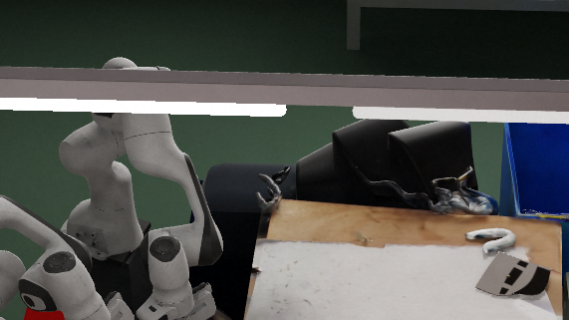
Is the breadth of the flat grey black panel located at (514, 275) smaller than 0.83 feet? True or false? true
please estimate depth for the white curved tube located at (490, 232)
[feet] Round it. 14
